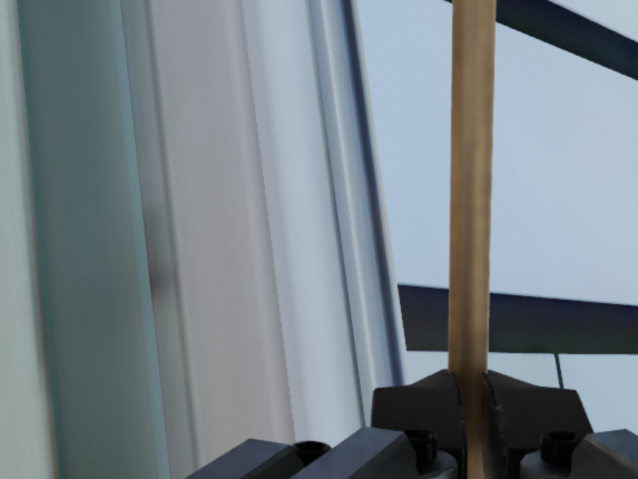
1. The point at 558,373 — depth?
114.2 cm
2. Is the plain wooden chopstick @ 470,214 less than 11 cm from the camera?
No
3. Camera-wise, the point at 370,461 or the point at 513,465, which is closer?
The point at 370,461
4. how far the point at 513,465 from the plain wooden chopstick @ 470,214
5.4 cm
5. What's the camera's distance to the point at 626,445?
14.9 cm
6. Roughly how far is the point at 626,445 from the point at 470,461 in the actual scene?
7.5 cm
7. How far away does the point at 470,461 sit from the point where this was shot?
22.3 cm
8. How far does the point at 541,413 lie from the point of view of this shot?
18.6 cm
